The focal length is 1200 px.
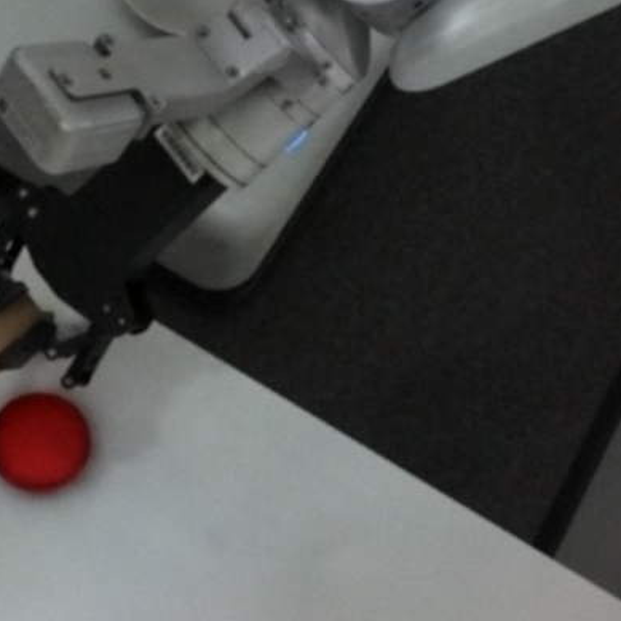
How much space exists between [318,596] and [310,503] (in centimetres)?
5.9

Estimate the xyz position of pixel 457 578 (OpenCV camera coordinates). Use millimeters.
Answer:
(94, 171, 762)

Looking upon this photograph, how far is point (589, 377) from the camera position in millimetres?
1671

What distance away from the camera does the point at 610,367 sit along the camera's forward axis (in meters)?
1.68

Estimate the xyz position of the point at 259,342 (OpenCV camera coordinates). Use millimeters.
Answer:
(-68, 42, 1588)

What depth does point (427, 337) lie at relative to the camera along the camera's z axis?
1642 mm

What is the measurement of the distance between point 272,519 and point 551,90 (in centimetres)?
122.6

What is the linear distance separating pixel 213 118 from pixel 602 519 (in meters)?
1.00

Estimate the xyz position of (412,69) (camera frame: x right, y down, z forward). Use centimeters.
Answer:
(4.2, -9.9, 51.3)

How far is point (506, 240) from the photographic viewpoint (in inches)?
67.75

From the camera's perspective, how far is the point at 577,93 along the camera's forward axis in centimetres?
183.4

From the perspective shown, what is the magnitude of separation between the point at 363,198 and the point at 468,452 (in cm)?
38.3

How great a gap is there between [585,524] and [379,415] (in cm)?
30.0

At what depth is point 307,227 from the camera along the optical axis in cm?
166.4

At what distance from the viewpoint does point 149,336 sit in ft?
2.55

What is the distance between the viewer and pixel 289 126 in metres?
0.54

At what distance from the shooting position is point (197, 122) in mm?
536

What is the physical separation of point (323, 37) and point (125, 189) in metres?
0.12
